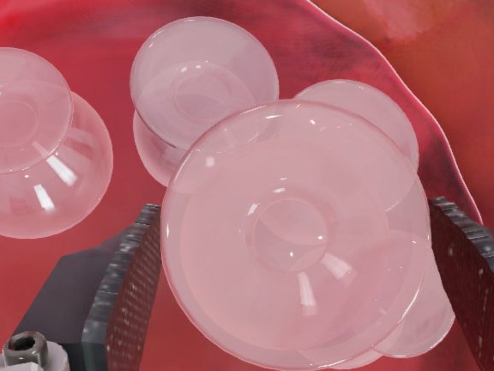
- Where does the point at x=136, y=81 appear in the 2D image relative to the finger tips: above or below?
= above
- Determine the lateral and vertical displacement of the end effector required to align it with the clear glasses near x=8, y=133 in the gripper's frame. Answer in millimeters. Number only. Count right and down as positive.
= [-113, 13]
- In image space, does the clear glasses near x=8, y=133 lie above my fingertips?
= yes
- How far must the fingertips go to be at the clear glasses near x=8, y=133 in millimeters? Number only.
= 159
